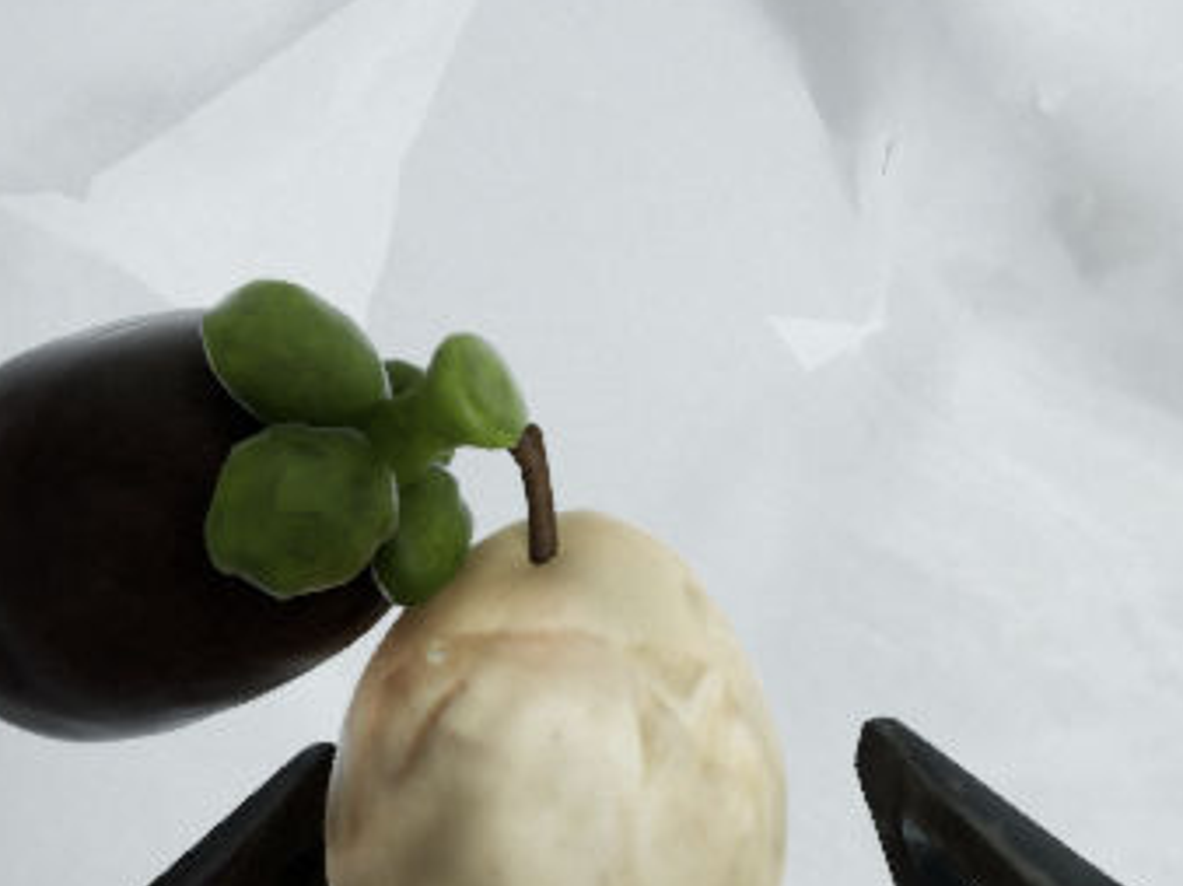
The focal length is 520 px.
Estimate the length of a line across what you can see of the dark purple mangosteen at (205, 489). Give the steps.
True size: about 4.8 cm
Edges: (136, 315), (284, 685)
Size in pixels = sqrt((284 - 136)^2 + (685 - 315)^2) = 399 px
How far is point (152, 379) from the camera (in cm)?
5.5
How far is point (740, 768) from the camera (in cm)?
6.5
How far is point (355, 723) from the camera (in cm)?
6.7
